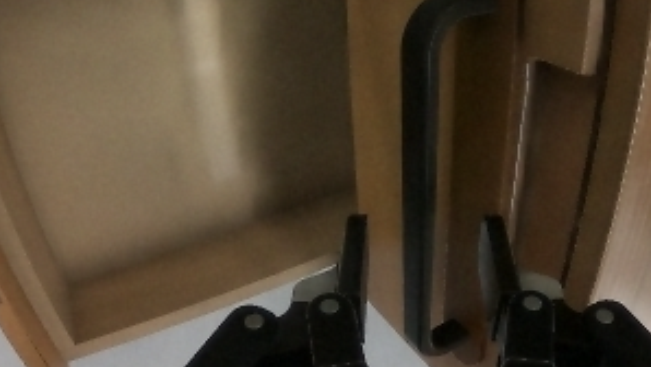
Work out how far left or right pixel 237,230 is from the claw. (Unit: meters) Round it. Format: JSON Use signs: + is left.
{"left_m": 0.14}
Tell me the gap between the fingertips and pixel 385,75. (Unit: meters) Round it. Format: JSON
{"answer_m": 0.10}
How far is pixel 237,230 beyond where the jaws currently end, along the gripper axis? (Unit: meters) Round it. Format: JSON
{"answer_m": 0.17}
